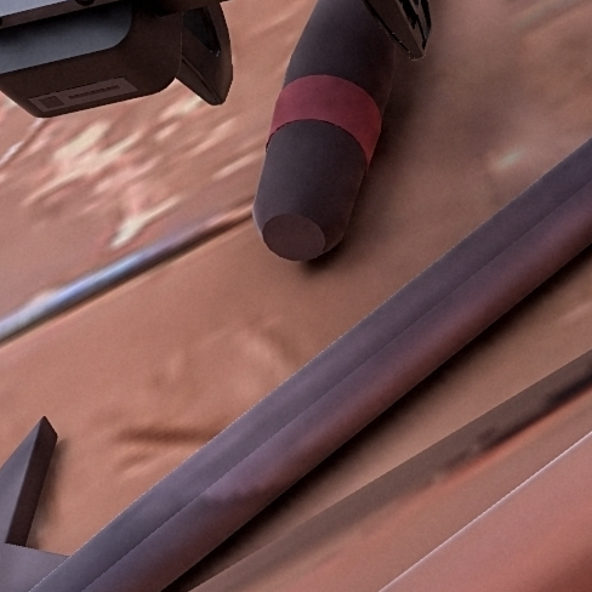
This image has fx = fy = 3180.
Operator: Judge whether the wooden tool handle at pixel (523, 585) lies more than 0.3 metres away from the camera. Yes or no?
Robot: Yes
Operator: What's the z-distance of the screwdriver handle at pixel (349, 79) from the camera? Round it.
Robot: Around 0.81 metres
Operator: Say which is more distant from the camera: point (212, 70) or point (510, 534).
Robot: Point (212, 70)
Operator: From where this photo was taken, how far away is point (307, 95)? Round it.
Robot: Around 0.81 metres
